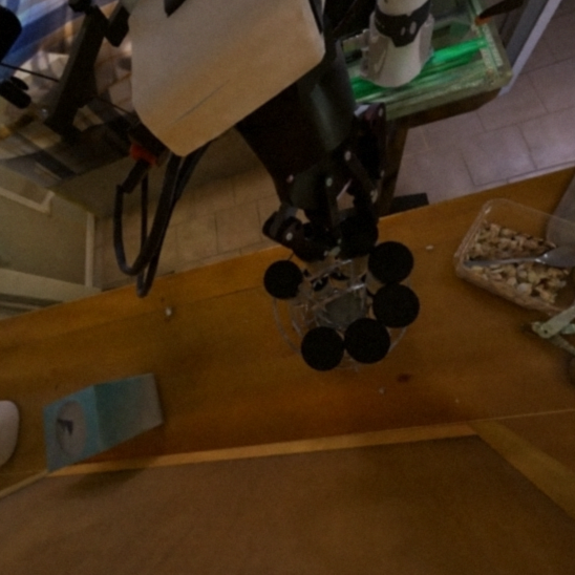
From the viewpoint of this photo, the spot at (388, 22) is 52.6 centimeters away.
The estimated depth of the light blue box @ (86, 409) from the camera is 43.3 centimeters.
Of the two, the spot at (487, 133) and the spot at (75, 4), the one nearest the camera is the spot at (75, 4).
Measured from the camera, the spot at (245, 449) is 45.5 centimeters away.
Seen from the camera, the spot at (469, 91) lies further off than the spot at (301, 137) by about 50.0 centimeters.
